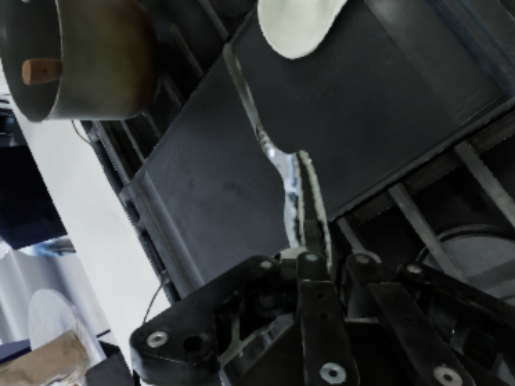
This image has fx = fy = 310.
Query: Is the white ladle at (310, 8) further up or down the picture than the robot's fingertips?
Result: up
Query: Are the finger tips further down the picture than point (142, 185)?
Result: yes
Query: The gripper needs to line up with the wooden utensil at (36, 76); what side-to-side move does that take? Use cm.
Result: left by 24.2 centimetres
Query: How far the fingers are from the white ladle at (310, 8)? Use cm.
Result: around 23.9 centimetres
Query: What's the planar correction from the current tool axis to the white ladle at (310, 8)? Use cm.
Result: right by 1.3 centimetres / up by 14.6 centimetres
